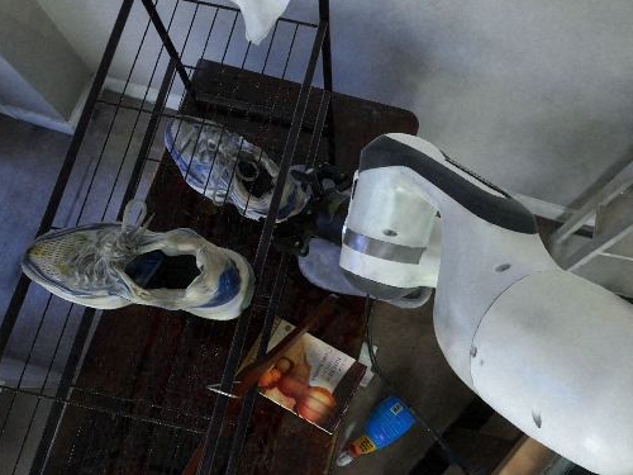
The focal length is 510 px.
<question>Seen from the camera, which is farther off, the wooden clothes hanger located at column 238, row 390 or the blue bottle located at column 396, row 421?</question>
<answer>I think the blue bottle.</answer>
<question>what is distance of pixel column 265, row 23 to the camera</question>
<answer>Looks like 749 millimeters.</answer>
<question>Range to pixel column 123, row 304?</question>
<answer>About 660 millimeters from the camera.</answer>
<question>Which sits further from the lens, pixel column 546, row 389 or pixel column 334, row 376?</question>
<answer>Pixel column 334, row 376, by depth.</answer>
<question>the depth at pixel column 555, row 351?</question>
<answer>About 274 millimeters.</answer>
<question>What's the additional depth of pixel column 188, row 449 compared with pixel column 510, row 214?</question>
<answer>My estimate is 526 millimeters.</answer>
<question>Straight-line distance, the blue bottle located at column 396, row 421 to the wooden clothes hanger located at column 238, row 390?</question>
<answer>Approximately 984 millimeters.</answer>
